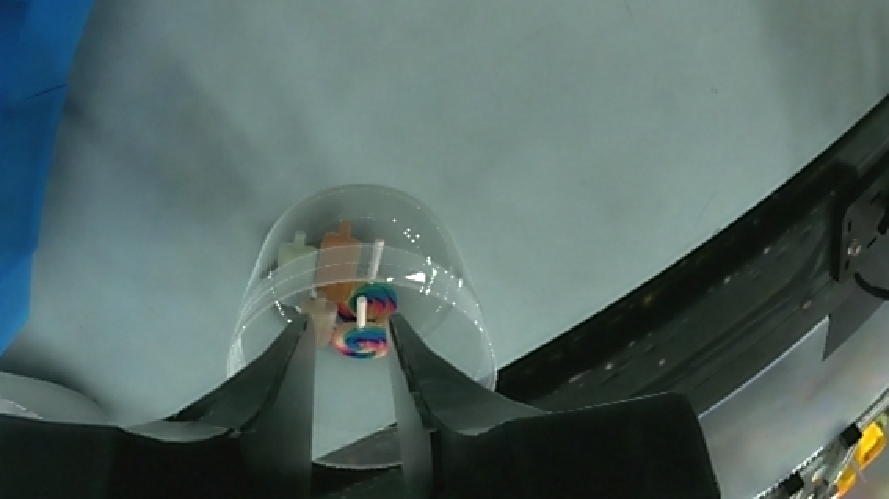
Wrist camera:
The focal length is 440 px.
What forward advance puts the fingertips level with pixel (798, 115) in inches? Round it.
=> Looks like 2 in.
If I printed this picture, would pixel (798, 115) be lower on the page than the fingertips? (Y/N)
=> N.
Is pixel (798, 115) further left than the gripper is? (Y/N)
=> N
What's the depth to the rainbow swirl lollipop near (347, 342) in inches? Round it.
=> The rainbow swirl lollipop near (347, 342) sits about 7 in away.
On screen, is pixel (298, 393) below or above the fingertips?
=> Pixel (298, 393) appears below the fingertips in the image.
